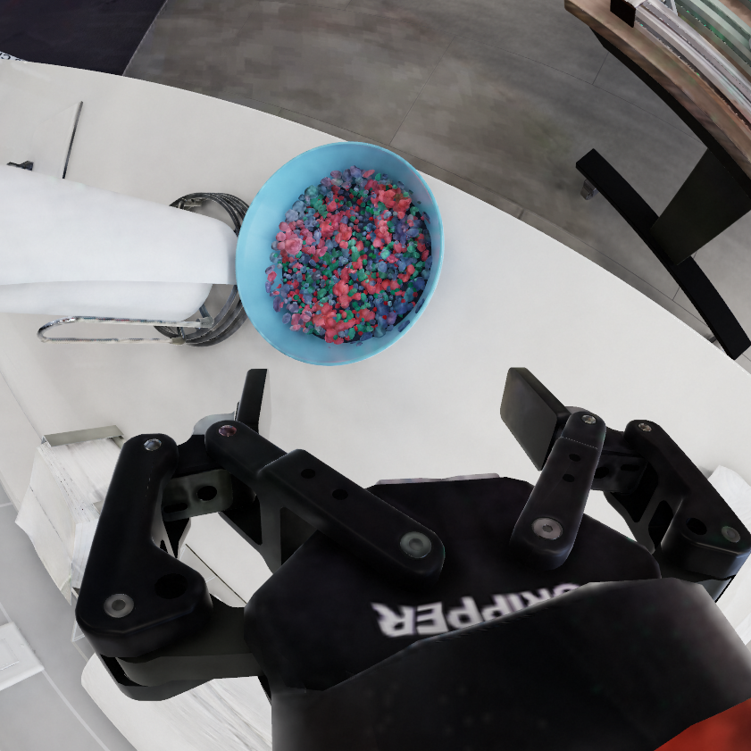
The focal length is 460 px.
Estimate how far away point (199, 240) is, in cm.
34.8
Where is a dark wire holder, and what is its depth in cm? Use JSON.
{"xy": [207, 326], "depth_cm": 41.4}
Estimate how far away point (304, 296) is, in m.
0.384
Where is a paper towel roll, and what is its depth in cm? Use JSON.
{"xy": [147, 269], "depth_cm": 30.4}
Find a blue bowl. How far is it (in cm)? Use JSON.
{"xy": [302, 350], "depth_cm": 35.9}
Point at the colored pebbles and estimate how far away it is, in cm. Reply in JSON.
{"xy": [372, 237], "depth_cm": 35.3}
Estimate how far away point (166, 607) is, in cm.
6.2
